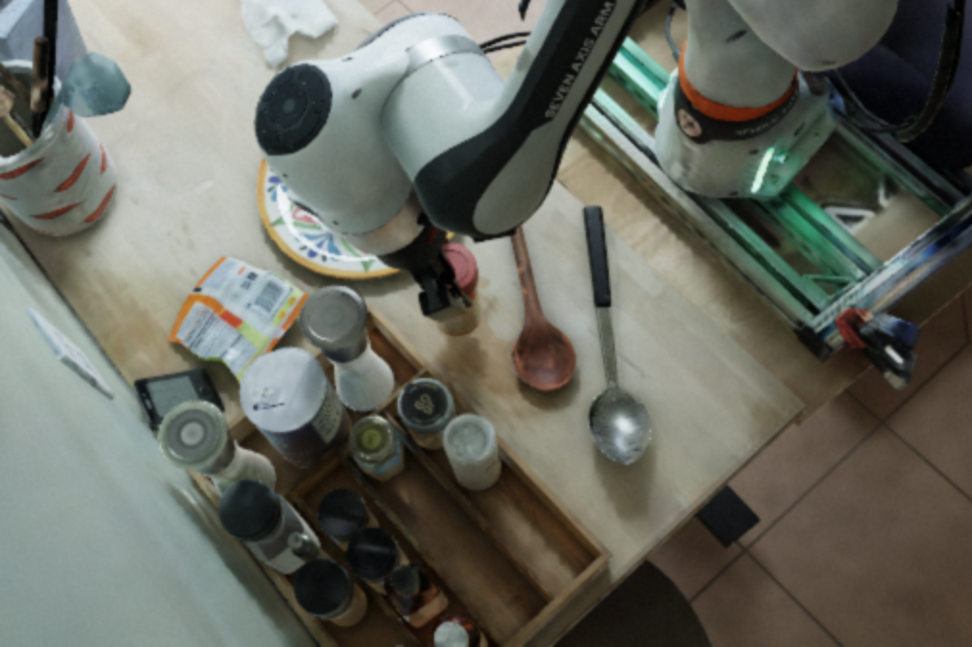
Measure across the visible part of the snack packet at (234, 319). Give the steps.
Actual size ~ 11.8 cm
Edges: (211, 360), (263, 271)
Apparent size = sqrt((263 - 211)**2 + (360 - 271)**2) = 103 px
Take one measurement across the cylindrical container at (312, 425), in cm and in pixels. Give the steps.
Actual size ~ 8.1 cm
Edges: (261, 432), (326, 375)
Apparent size = sqrt((326 - 261)**2 + (432 - 375)**2) = 86 px
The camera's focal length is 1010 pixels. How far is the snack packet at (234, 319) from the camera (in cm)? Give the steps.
Distance = focal length * actual size / apparent size = 1010 * 11.8 / 103 = 115.7 cm
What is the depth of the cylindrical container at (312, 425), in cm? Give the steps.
Distance = focal length * actual size / apparent size = 1010 * 8.1 / 86 = 95.1 cm
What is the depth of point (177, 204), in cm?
124.8
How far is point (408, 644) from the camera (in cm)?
99.1
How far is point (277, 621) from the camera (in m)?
0.919
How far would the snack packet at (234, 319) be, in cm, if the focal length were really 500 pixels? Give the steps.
Distance = focal length * actual size / apparent size = 500 * 11.8 / 103 = 57.3 cm
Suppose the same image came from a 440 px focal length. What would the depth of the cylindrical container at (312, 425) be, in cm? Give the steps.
Distance = focal length * actual size / apparent size = 440 * 8.1 / 86 = 41.4 cm
